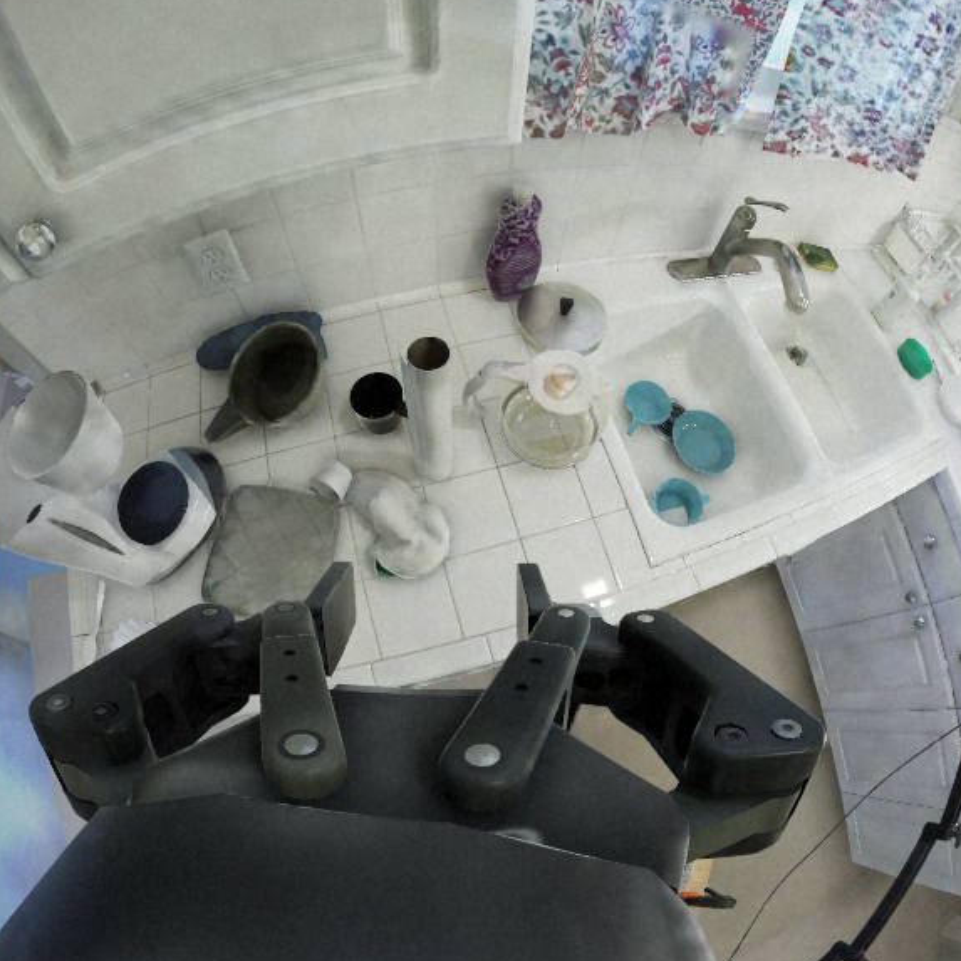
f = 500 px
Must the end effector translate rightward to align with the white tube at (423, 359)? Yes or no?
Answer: no
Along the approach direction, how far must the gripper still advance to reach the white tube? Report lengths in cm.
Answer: 36.6 centimeters
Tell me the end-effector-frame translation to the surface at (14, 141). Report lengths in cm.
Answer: 25.8 centimeters to the left / 22.8 centimeters up / 3.6 centimeters forward
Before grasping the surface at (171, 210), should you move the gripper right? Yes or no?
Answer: no
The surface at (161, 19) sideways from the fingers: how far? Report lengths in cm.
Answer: 14.7 centimeters to the left
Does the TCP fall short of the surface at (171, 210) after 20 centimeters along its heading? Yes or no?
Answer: no
